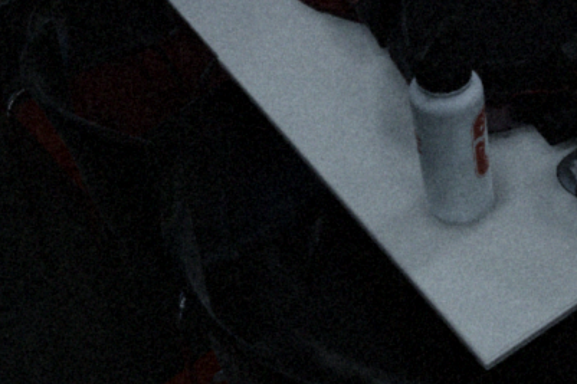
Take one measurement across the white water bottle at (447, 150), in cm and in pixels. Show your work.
Physical size ~ 8.8 cm
Edges: (417, 154), (487, 145)
Size in pixels = sqrt((487 - 417)**2 + (154 - 145)**2) = 71 px
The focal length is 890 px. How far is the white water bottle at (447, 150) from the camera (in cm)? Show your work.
Distance from the camera = focal length * physical size / size in pixels = 890 * 8.8 / 71 = 110.3 cm
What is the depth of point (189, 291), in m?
1.022
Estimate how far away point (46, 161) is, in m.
2.494
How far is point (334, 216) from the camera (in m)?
2.194
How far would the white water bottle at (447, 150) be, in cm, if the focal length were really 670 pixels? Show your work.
Distance from the camera = focal length * physical size / size in pixels = 670 * 8.8 / 71 = 83.0 cm
